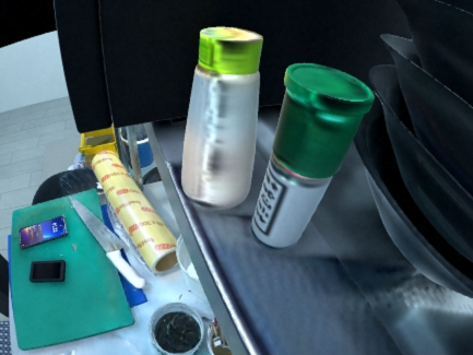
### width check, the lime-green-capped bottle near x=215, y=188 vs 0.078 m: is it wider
no

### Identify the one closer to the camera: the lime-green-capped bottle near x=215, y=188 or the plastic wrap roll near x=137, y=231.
the lime-green-capped bottle

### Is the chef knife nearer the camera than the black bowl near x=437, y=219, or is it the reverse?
the black bowl

